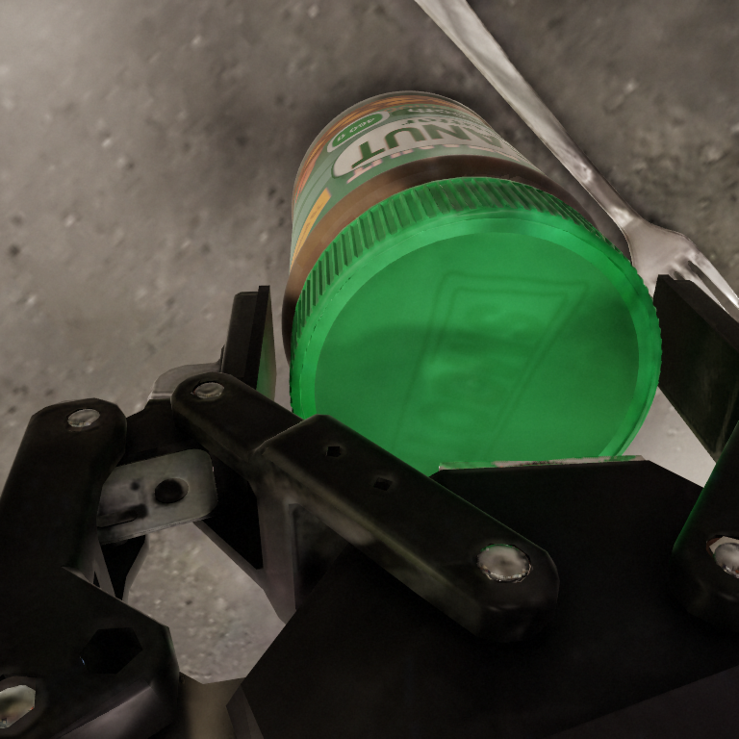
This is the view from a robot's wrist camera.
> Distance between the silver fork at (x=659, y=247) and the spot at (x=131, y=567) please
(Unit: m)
Roughly 0.217 meters.
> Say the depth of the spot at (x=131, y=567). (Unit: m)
Roughly 0.112 meters.
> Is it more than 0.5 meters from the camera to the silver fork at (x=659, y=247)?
Nope.
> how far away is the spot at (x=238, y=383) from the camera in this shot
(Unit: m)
Roughly 0.114 meters.
